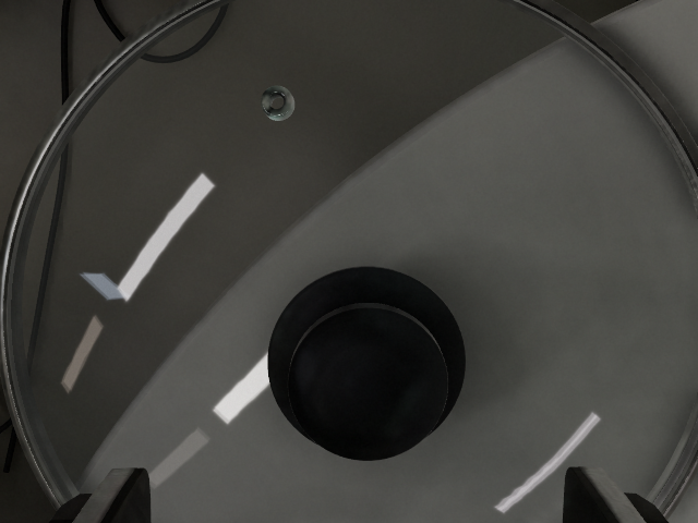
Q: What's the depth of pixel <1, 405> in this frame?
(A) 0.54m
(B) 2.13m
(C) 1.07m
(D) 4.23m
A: C
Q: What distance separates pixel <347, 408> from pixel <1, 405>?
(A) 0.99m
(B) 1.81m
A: A
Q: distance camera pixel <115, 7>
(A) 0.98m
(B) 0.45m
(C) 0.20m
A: A
